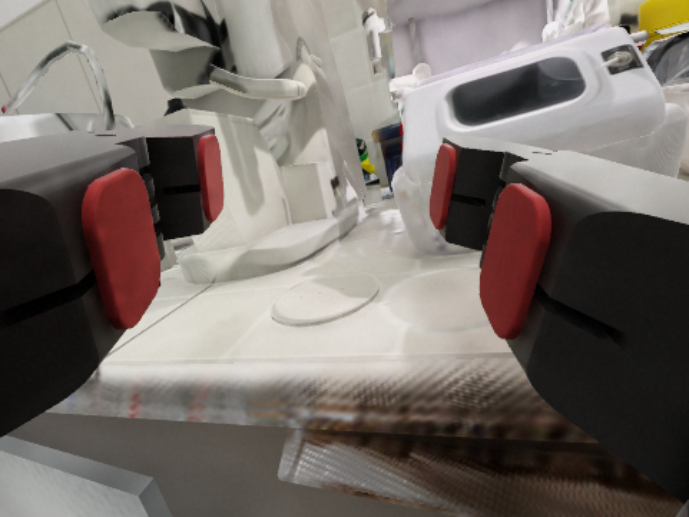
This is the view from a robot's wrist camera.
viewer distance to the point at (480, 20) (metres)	0.324
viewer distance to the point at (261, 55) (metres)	0.326
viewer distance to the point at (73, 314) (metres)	0.062
